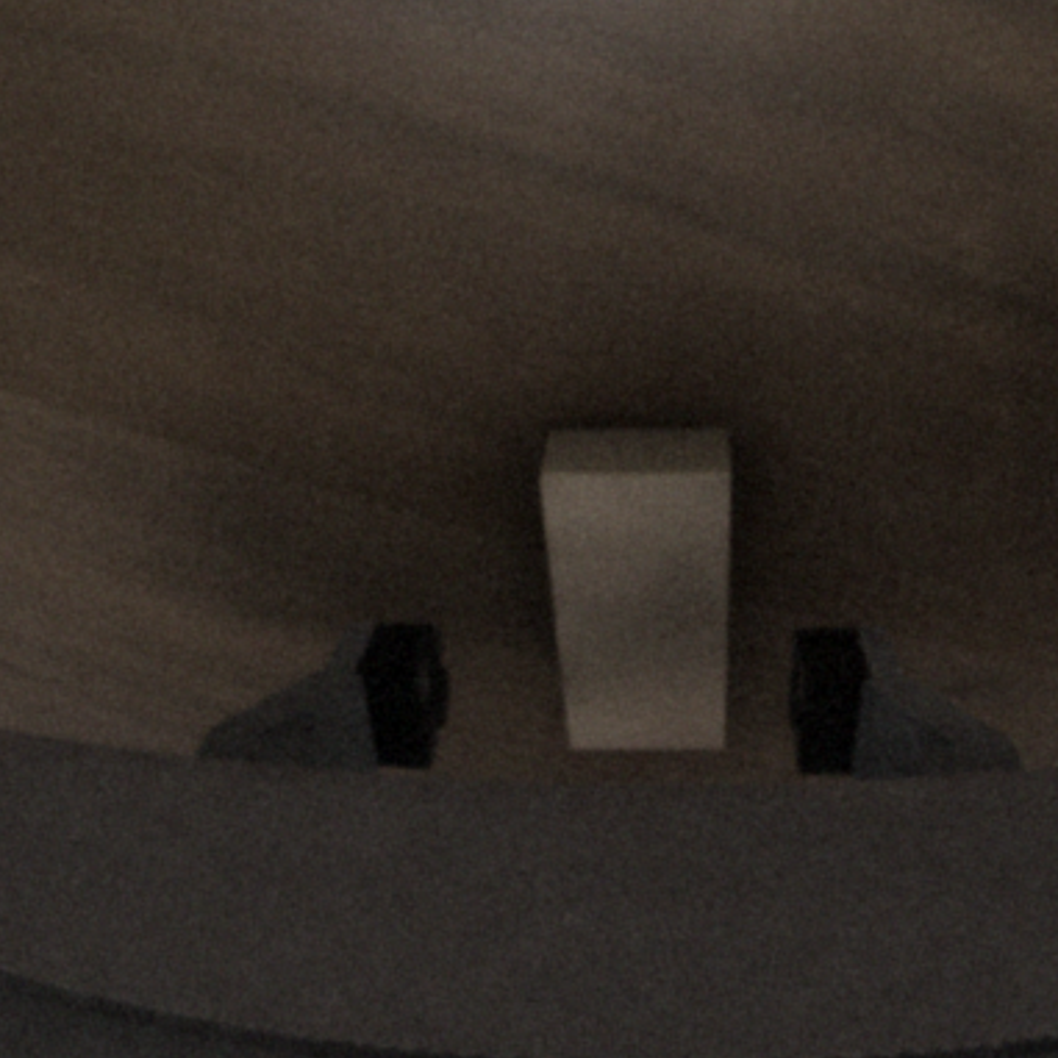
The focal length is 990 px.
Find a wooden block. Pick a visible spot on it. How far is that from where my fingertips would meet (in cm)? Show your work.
Where the fingertips would meet: at (616, 658), depth ≈ 15.7 cm
Wooden block: at (637, 559), depth ≈ 15.4 cm
Forward = object depth - fingertip depth = 15.4 - 15.7 = -0.3 cm
Right of the fingertips ≈ 0.4 cm
Down from the fingertips ≈ -1.7 cm
Total distance = √(forward² + right² + down²) = √((-0.3)² + 0.4² + (-1.7)²) = 1.8 cm
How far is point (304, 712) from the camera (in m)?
0.127
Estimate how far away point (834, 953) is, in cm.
8.1
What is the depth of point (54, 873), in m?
0.083
